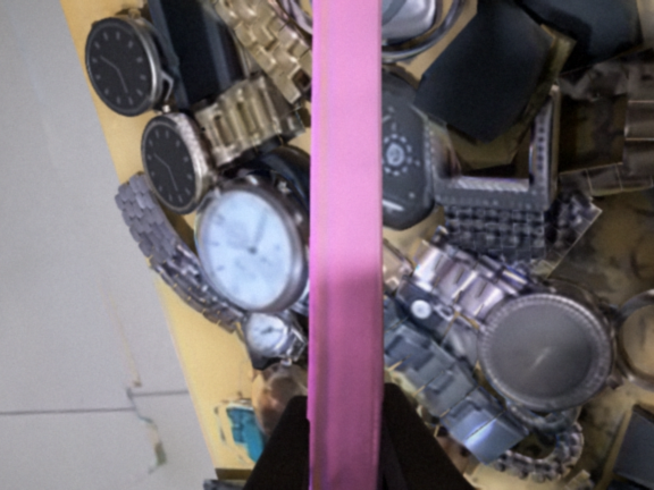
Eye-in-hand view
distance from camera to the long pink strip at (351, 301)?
~12.1 cm
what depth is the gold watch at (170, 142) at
~27.2 cm
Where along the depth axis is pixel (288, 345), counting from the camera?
~28.7 cm
